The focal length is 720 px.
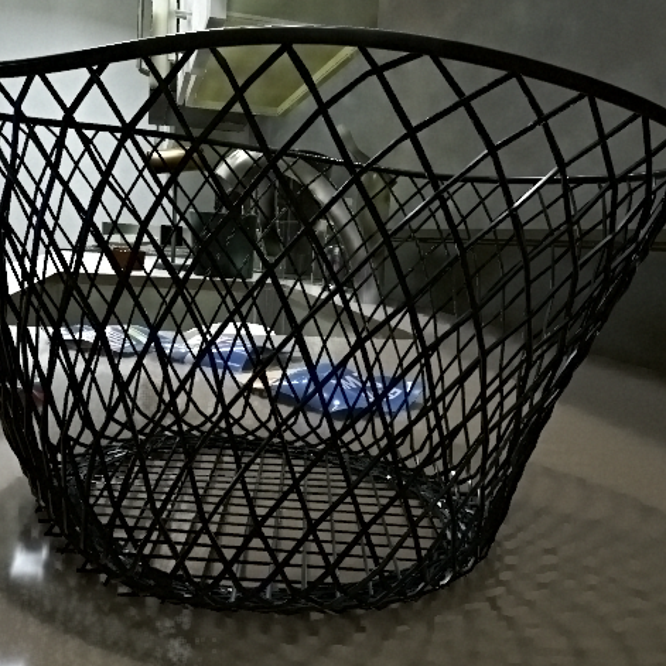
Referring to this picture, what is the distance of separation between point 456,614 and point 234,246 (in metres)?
1.206

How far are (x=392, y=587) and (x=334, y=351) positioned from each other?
0.382 metres

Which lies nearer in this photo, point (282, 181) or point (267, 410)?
point (282, 181)

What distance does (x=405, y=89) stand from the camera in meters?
1.187

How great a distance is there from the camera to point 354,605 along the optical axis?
0.145 metres

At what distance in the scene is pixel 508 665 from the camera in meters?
0.135

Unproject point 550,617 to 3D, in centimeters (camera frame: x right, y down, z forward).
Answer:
(4.8, 6.2, 15.4)

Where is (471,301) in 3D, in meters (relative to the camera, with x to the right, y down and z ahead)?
(0.025, -0.005, 0.128)

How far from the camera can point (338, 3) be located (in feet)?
4.344

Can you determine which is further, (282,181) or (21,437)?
(21,437)

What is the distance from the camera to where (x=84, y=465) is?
0.754 feet

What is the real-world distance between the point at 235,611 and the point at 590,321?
3.73 inches

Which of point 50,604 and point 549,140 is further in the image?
point 50,604

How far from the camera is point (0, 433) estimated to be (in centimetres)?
26.6

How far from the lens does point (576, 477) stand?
25.8 cm

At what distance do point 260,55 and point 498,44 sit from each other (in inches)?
33.57

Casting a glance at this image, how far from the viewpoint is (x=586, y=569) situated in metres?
0.180

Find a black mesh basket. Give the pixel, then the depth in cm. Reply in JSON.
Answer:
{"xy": [85, 530], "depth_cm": 15.2}
